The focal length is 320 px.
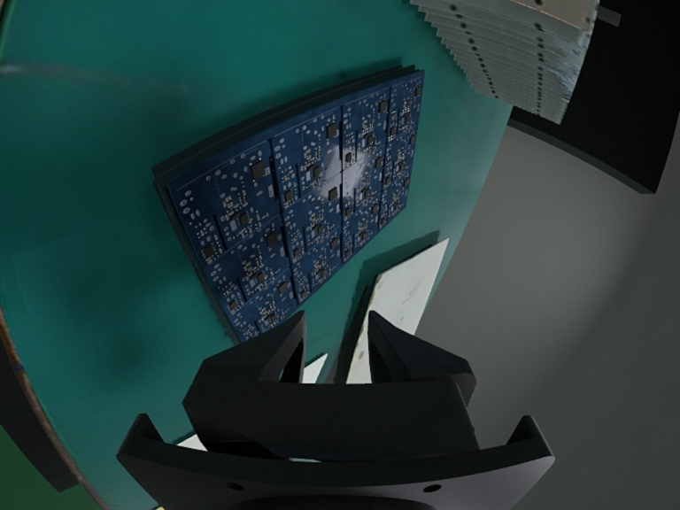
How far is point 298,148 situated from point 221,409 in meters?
0.120

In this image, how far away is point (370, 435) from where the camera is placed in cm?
6.1

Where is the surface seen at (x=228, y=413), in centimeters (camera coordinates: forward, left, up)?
(6.6, 2.6, -3.8)

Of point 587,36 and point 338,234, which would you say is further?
point 338,234

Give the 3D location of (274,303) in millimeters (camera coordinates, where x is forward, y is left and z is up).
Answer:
(195, 41, -30)

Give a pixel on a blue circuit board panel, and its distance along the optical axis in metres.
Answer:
[264,279], 0.176 metres

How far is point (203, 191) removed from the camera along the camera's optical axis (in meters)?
0.115

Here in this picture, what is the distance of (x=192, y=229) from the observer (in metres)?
0.119

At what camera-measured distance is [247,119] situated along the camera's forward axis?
137mm

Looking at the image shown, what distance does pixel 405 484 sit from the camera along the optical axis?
0.159ft

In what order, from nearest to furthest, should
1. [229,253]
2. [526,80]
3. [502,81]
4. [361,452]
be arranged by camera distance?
[361,452] < [229,253] < [526,80] < [502,81]

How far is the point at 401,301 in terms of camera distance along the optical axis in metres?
0.477

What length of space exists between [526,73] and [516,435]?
0.263 metres

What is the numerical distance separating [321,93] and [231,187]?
84 mm

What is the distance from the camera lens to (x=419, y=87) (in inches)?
8.16

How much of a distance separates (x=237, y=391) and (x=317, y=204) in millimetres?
129

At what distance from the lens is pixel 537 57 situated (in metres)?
0.165

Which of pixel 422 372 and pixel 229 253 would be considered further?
pixel 229 253
